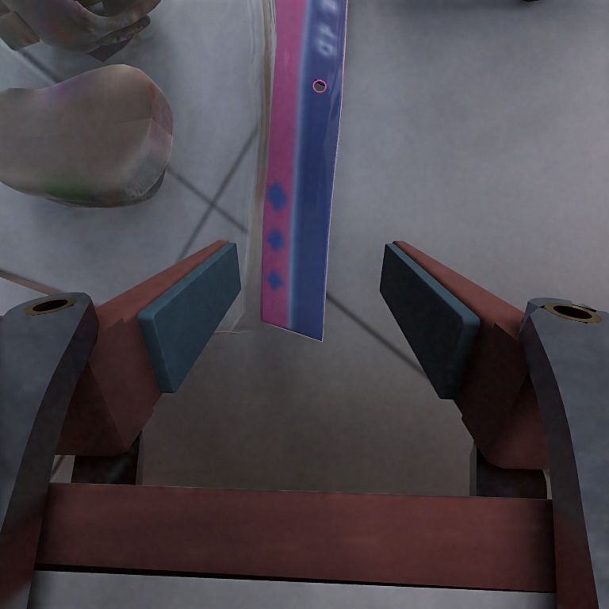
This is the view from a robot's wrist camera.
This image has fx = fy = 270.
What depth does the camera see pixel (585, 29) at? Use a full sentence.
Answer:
The camera sees pixel (585, 29) at a depth of 15.2 cm.
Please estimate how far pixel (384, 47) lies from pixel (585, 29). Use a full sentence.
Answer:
A straight line from pixel (384, 47) to pixel (585, 29) would be 11.0 cm long.
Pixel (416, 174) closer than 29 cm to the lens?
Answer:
Yes
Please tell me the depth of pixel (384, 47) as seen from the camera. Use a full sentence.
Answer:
Measured from the camera, pixel (384, 47) is 17.0 cm away.
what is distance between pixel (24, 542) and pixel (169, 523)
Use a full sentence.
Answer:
Measured point to point, pixel (24, 542) and pixel (169, 523) are 0.8 cm apart.
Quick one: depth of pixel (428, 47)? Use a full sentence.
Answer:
The camera is separated from pixel (428, 47) by 16.6 cm.
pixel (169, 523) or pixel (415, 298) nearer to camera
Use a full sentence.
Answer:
Between pixel (169, 523) and pixel (415, 298), the one more in the foreground is pixel (169, 523).
